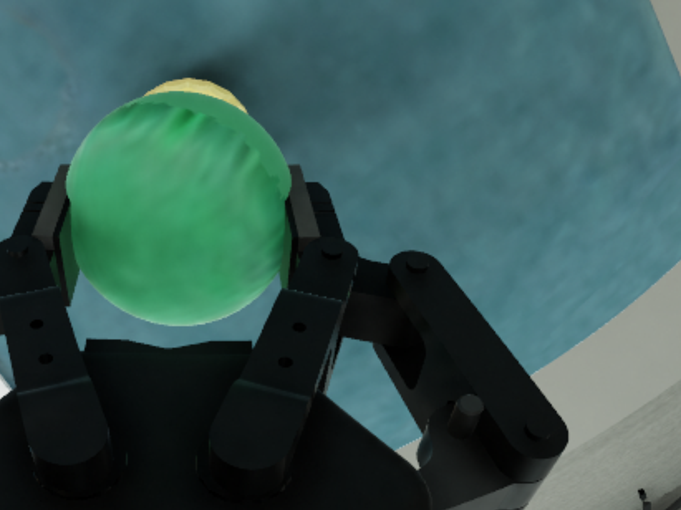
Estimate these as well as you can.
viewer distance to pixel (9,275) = 0.12 metres
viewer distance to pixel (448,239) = 0.30 metres
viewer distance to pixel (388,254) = 0.30 metres
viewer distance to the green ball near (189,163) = 0.14 metres
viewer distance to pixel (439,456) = 0.11 metres
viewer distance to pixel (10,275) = 0.12 metres
